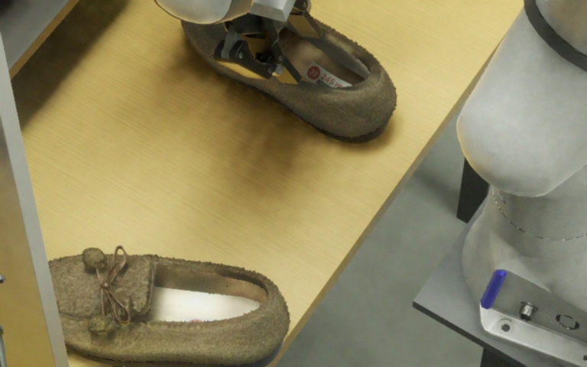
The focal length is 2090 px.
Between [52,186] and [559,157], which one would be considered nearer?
[559,157]

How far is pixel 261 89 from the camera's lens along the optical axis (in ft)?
6.76

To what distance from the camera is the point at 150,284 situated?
1.87m

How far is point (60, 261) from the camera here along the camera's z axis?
75.96 inches

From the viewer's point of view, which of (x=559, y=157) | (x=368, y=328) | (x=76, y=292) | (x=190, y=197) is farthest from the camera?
(x=368, y=328)

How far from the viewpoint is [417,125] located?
2.06m

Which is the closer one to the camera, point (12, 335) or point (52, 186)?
point (12, 335)

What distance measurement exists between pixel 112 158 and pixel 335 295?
812mm

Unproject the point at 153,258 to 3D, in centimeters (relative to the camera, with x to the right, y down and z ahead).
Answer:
(-12.7, 6.7, 189.0)

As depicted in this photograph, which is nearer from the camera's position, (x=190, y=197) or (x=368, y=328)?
(x=190, y=197)

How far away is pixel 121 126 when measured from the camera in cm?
206.1

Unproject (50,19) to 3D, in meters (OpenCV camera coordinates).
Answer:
(-0.228, -0.154, 1.971)

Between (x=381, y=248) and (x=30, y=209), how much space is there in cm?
137.5

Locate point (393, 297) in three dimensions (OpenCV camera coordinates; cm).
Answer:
(13.3, 15.3, 279.9)

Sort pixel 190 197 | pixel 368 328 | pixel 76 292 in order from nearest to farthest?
1. pixel 76 292
2. pixel 190 197
3. pixel 368 328

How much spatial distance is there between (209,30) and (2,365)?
857 millimetres

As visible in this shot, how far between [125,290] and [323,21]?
404 millimetres

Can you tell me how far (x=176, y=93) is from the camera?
2081 mm

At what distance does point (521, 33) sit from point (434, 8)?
537 millimetres

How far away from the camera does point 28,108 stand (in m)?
2.07

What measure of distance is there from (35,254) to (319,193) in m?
0.52

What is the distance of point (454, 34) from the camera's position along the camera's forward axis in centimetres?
211.9

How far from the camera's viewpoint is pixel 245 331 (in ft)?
6.12
